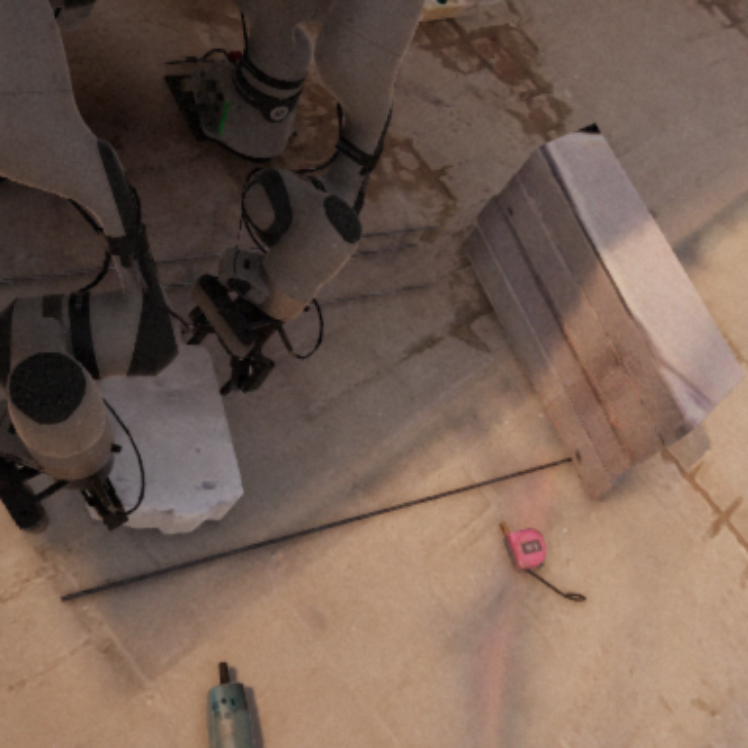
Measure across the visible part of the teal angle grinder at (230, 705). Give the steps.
Actual span: about 5.3 cm
Opposite edges: (206, 705), (248, 705)
Span in the image = 248 - 206 = 42 px
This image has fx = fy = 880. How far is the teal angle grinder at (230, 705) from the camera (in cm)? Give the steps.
Depth = focal length * actual span / span in the image = 880 * 5.3 / 42 = 111.0 cm
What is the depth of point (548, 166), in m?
1.622
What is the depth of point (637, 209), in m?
1.687
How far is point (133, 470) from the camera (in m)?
1.182
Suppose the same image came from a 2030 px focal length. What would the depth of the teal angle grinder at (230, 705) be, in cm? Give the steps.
Depth = focal length * actual span / span in the image = 2030 * 5.3 / 42 = 256.2 cm
